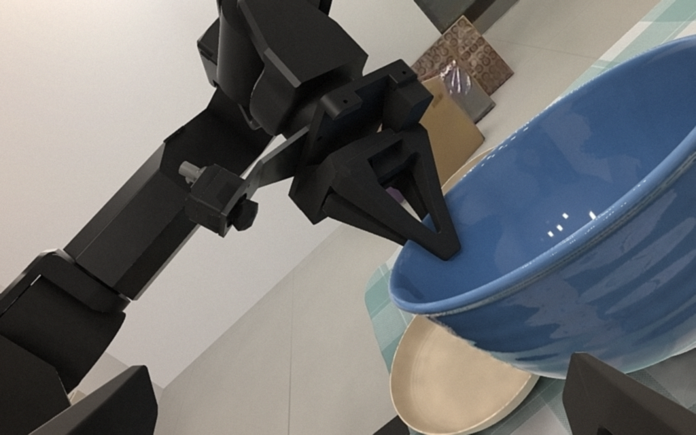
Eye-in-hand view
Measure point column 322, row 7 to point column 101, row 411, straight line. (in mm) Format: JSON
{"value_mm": 315}
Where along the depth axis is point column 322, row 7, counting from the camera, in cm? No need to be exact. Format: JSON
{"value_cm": 34}
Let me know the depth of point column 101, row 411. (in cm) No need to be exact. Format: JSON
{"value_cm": 9}
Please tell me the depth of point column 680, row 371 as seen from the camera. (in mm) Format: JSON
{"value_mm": 372}
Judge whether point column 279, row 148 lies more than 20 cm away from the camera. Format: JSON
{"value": true}
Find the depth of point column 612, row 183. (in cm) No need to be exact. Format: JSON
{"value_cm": 28}
